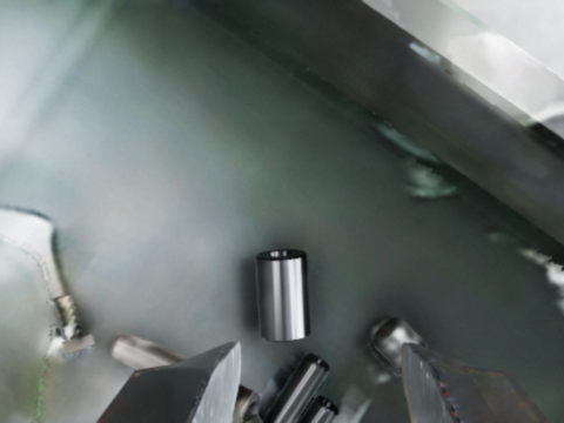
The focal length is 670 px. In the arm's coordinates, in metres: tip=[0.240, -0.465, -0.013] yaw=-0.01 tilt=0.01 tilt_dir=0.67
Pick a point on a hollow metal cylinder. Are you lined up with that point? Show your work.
Hollow metal cylinder: pixel (291, 275)
Going straight down, the gripper lands at: (317, 277)
Error right in the picture ≈ -0.008 m
Error up in the picture ≈ 0.004 m
Picture right, in the arm's axes = (cos(yaw), sin(yaw)) = (cos(-0.01), sin(-0.01)) = (1.000, -0.010)
Picture up, in the arm's axes = (-sin(yaw), cos(yaw)) = (0.010, 1.000)
Move = error right · picture right + error up · picture up = -0.008 · (1.000, -0.010) + 0.004 · (0.010, 1.000) = (-0.008, 0.004) m
Goal = tip + move = (0.240, -0.465) + (-0.008, 0.004) = (0.232, -0.461) m
Distance to move = √((-0.008)² + 0.004²) = 0.009 m
Lined up (within 0.02 m)? 0.009 < 0.02, so yes
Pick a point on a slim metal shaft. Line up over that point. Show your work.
Slim metal shaft: pixel (314, 368)
Going straight down, the gripper lands at: (317, 277)
Error right in the picture ≈ -0.002 m
Error up in the picture ≈ -0.027 m
Picture right, in the arm's axes = (cos(yaw), sin(yaw)) = (cos(-0.01), sin(-0.01)) = (1.000, -0.010)
Picture up, in the arm's axes = (-sin(yaw), cos(yaw)) = (0.010, 1.000)
Move = error right · picture right + error up · picture up = -0.002 · (1.000, -0.010) + (-0.027) · (0.010, 1.000) = (-0.002, -0.027) m
Goal = tip + move = (0.240, -0.465) + (-0.002, -0.027) = (0.238, -0.492) m
Distance to move = √((-0.002)² + (-0.027)²) = 0.027 m
Lined up before moving (within 0.02 m)? 0.027 ≥ 0.02, so no
